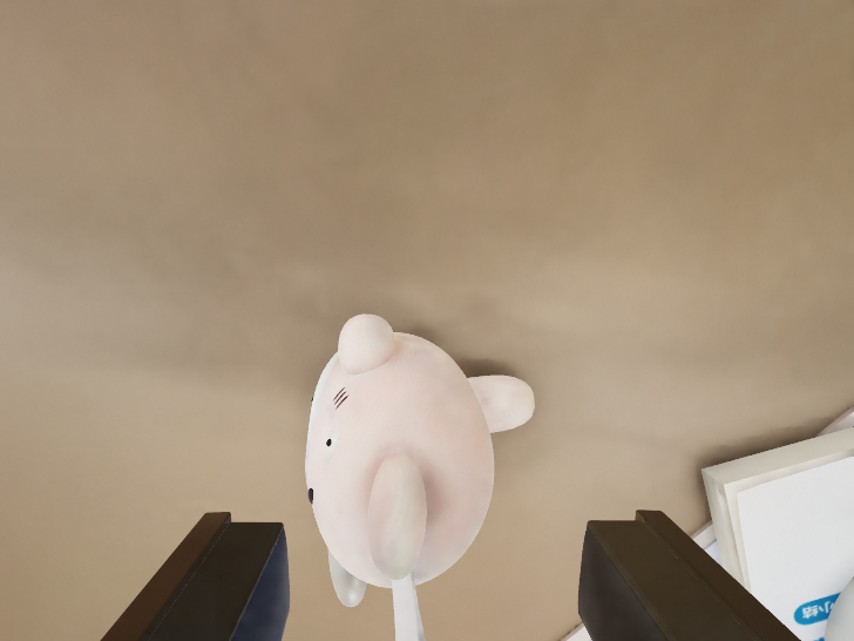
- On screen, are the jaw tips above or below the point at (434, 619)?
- Above.
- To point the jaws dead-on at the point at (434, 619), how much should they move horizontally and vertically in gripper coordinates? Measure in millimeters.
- 13 mm to the right, 145 mm down.
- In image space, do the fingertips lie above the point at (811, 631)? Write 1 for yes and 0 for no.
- 1.
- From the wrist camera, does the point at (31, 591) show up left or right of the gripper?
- Left.
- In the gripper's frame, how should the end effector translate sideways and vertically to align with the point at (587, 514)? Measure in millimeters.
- 95 mm to the right, 77 mm down.
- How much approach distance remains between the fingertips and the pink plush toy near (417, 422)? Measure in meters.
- 0.034 m.
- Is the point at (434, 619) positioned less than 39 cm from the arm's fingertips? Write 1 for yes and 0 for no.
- 1
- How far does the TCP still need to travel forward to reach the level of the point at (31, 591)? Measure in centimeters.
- 11.2 cm.
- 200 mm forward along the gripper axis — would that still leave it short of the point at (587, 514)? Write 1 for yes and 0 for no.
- 0
